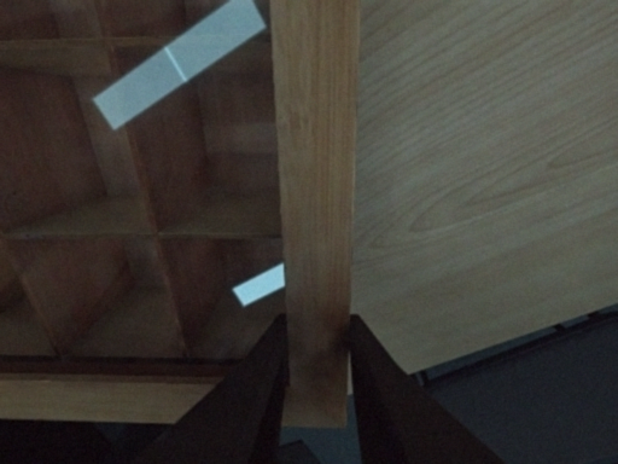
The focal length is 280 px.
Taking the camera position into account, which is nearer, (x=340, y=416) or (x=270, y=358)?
(x=270, y=358)

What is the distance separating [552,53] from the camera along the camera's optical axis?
150mm

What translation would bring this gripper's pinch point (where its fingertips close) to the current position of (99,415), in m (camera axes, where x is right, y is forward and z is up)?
(-0.096, 0.017, -0.045)

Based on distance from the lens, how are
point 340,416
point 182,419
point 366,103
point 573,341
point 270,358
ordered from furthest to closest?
point 573,341, point 366,103, point 340,416, point 270,358, point 182,419

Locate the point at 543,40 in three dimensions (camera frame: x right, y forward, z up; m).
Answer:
(0.123, 0.148, 0.100)

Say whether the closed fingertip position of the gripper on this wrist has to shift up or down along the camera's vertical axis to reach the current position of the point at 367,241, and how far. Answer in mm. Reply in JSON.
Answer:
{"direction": "up", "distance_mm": 30}

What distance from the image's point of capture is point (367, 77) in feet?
0.518

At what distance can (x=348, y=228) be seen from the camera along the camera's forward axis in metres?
0.091

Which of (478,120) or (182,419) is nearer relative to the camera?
(182,419)

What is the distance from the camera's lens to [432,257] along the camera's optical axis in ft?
0.652

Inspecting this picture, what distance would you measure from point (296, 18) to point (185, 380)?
0.441 ft

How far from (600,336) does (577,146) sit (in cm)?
43.9

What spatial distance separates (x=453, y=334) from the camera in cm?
22.4

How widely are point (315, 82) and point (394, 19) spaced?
0.107m

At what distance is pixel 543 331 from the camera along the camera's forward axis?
0.966 m

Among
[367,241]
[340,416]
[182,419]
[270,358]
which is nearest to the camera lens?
[182,419]

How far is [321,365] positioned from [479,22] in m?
0.184

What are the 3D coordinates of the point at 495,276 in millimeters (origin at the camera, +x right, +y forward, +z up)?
(134, 202, -32)

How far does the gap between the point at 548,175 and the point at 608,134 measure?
3.6cm

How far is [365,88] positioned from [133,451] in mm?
552

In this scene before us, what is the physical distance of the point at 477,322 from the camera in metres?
0.218

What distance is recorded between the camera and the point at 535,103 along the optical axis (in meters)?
0.159

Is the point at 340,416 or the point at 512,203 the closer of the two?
the point at 340,416

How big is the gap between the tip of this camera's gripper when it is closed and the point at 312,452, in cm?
150.5

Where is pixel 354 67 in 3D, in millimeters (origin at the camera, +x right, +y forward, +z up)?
(12, 76, 44)

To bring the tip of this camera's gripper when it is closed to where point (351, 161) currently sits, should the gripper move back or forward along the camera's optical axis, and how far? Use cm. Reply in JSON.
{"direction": "back", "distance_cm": 2.4}

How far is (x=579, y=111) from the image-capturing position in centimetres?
16.0
